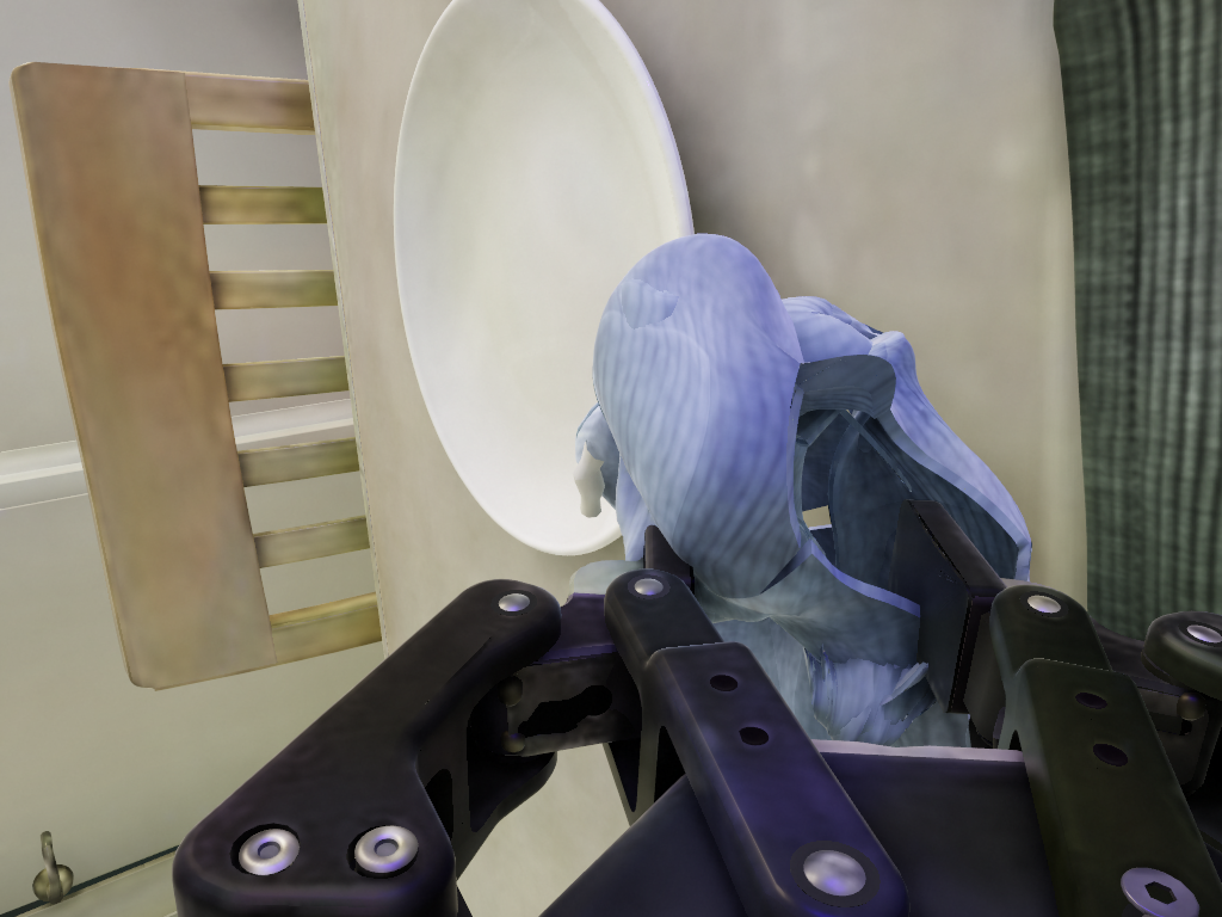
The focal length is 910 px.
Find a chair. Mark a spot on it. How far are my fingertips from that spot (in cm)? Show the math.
Where the fingertips would meet: pixel (785, 537), depth ≈ 17.3 cm
Chair: pixel (158, 361), depth ≈ 61.8 cm
Forward = object depth - fingertip depth = 61.8 - 17.3 = 44.5 cm
Right of the fingertips ≈ -34.2 cm
Down from the fingertips ≈ -8.1 cm
Distance = √(forward² + right² + down²) = √(44.5² + (-34.2)² + (-8.1)²) = 56.7 cm
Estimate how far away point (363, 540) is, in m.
0.70
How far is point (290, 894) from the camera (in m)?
0.07
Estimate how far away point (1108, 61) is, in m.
0.17
